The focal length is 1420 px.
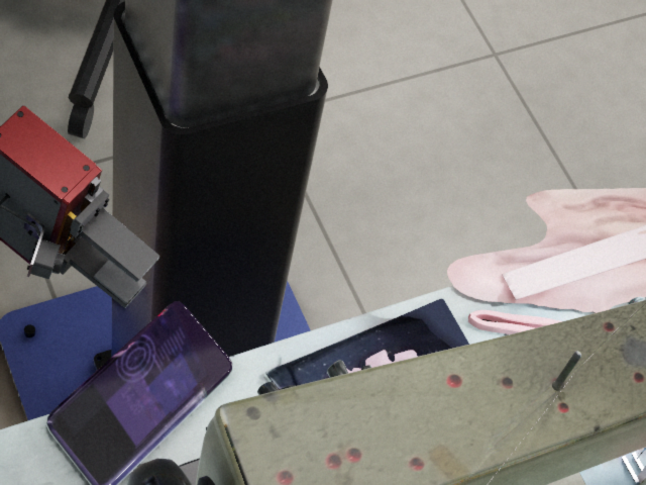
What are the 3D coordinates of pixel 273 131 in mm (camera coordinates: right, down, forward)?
(-47, -105, 1347)

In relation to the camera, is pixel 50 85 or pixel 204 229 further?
pixel 50 85

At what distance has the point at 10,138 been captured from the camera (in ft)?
3.693

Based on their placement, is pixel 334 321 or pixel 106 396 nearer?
pixel 106 396

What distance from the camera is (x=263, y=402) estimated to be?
886 millimetres

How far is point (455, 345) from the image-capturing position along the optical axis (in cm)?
123.1

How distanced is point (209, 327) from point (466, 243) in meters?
0.679

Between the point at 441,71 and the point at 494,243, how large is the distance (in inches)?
13.42

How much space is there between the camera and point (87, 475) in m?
1.119

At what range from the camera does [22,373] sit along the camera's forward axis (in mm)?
1972

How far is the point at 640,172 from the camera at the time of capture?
91.63 inches

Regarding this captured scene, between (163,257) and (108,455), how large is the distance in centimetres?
37.6

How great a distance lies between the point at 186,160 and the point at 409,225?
926mm

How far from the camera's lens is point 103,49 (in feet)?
7.188

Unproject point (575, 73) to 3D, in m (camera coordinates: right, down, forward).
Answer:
(0.430, -0.287, 2.423)

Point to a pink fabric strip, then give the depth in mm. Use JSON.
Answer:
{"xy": [583, 264], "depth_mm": 1271}

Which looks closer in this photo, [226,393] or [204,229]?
[226,393]

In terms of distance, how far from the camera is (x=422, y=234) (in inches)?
86.94

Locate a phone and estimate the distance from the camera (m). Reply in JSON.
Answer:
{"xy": [167, 392], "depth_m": 1.165}
